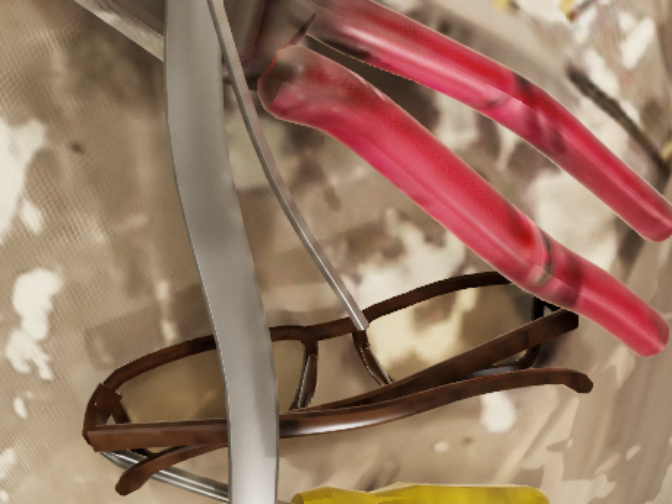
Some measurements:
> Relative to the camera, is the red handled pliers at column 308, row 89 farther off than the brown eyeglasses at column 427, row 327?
No
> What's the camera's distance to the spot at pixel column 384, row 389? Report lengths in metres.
0.14 metres
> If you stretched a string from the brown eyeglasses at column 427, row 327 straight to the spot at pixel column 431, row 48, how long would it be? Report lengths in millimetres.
77 millimetres
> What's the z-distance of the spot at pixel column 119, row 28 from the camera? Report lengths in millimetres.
111 millimetres
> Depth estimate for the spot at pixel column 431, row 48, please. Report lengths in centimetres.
13 centimetres
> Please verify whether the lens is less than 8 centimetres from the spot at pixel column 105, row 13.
No
